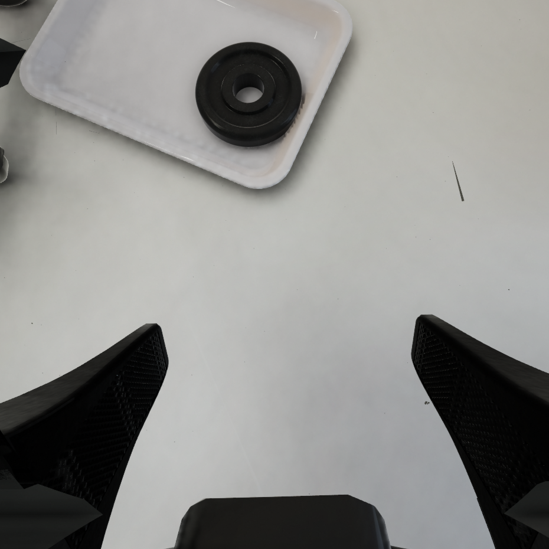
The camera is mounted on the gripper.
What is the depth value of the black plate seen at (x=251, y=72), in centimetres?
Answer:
About 27.9 centimetres.
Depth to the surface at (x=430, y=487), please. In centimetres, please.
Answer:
About 25.1 centimetres.
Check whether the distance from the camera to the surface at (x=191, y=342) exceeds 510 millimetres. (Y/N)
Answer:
N.
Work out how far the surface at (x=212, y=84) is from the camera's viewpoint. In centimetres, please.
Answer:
About 28.1 centimetres.
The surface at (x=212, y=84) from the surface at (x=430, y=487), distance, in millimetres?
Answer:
About 385 millimetres.
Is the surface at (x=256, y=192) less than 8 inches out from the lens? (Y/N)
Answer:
N.
